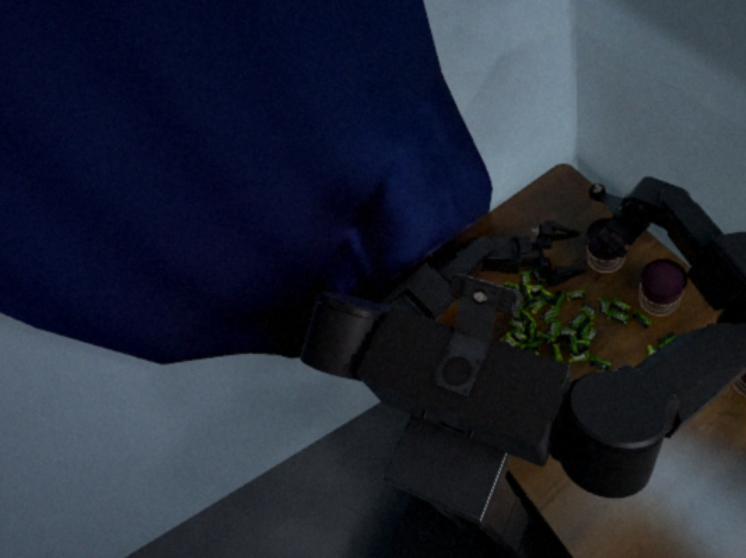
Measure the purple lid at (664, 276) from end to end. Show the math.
Physical span ~ 10.2 cm
Edges: (664, 259), (664, 304)
Span in pixels = 304 - 259 = 45 px
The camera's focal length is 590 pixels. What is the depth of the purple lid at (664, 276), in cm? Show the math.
Distance from the camera = focal length * physical span / span in pixels = 590 * 10.2 / 45 = 133.7 cm
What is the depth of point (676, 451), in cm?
116.2
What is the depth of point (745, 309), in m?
0.881
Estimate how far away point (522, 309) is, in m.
1.373
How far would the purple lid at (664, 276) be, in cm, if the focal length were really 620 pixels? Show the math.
Distance from the camera = focal length * physical span / span in pixels = 620 * 10.2 / 45 = 140.5 cm
